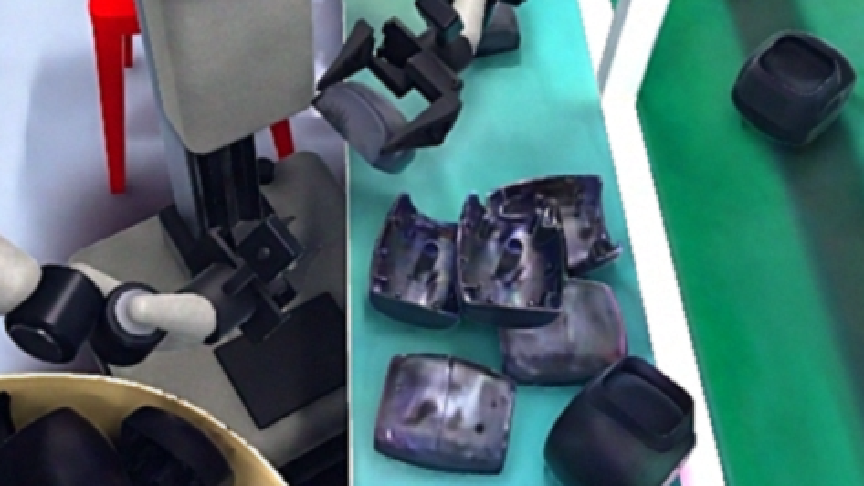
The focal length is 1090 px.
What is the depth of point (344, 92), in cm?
106.7
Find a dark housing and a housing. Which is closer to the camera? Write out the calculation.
Dark housing: pixel (437, 428), depth ≈ 96.9 cm
Housing: pixel (90, 479), depth ≈ 107.8 cm
Compare the depths: 96.9 < 107.8
Closer: dark housing
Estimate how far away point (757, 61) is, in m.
1.186
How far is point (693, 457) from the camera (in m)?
1.003
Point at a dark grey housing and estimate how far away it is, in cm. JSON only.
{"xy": [364, 128], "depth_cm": 105.8}
